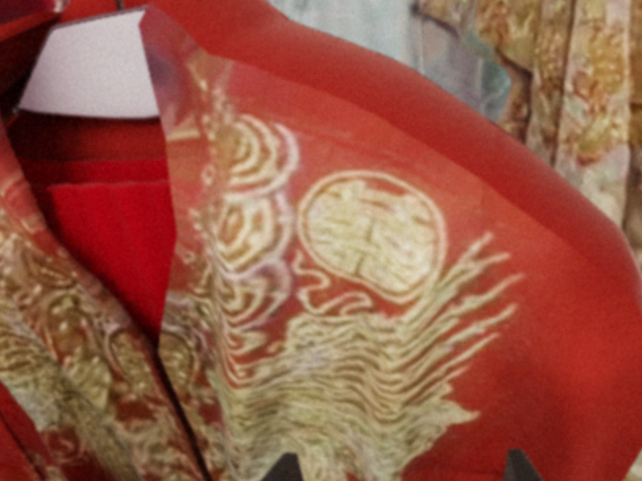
**Question:** Work out how far point <84, 161> is from the camera's viewpoint. I need it in inches.
**Answer:** 10.0

**Question:** Give me the depth of point <511, 57>. I need it in inches.
**Answer:** 14.5

**Question:** Say how far point <40, 407> is from point <145, 385>. I need it in inches.
**Answer:** 3.4

**Question:** the depth at point <40, 407> (inches)?
**Answer:** 11.2

**Question:** Tell me how far into the scene point <145, 385> sits, measured from the camera. I need it in inches.
**Answer:** 10.1

**Question:** How far from the camera would you say point <415, 335> is (inches)?
**Answer:** 7.0

**Question:** Of point <190, 388> and point <259, 158>, which is a longer way from the camera?
**Answer:** point <190, 388>

